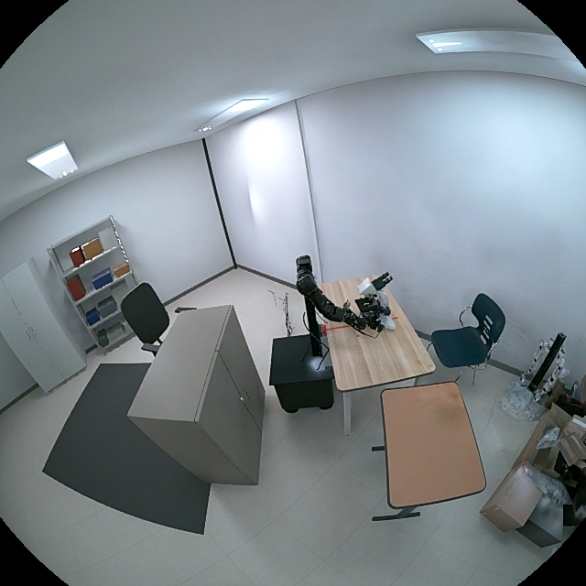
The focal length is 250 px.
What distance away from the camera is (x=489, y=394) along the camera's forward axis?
1657 millimetres

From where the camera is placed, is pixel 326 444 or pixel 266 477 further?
pixel 326 444

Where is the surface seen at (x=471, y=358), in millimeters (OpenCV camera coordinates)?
(1394, 512, 1605)

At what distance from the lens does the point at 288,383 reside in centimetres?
169.1

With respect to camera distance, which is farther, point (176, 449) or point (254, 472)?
point (254, 472)

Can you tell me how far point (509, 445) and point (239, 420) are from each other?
206.2 cm

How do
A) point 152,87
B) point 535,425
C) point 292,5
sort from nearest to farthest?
1. point 292,5
2. point 152,87
3. point 535,425

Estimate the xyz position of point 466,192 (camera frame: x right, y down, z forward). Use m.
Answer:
(1.304, -0.753, 1.497)

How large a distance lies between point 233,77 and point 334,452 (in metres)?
2.67

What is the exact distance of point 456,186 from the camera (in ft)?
5.03

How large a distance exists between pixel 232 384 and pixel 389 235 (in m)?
1.84

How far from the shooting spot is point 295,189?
2791 mm

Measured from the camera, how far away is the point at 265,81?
1.36m

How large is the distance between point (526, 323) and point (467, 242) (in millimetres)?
896

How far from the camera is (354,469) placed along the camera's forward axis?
1474 millimetres

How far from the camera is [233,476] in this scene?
4.342 ft

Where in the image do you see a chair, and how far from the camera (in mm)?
(456, 345), 1753 mm

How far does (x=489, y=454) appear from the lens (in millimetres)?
1224
